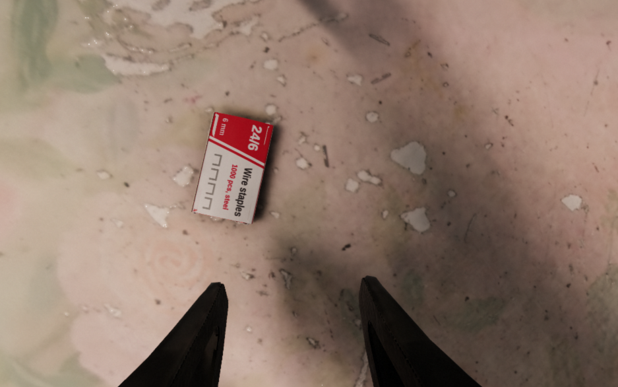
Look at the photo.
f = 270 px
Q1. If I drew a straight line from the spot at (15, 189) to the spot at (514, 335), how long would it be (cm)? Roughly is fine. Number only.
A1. 28

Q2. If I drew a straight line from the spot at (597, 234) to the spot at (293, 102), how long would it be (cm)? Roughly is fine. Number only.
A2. 19

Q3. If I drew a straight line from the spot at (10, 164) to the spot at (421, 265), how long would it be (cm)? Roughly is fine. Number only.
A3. 23

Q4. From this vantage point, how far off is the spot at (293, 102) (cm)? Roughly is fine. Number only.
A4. 15

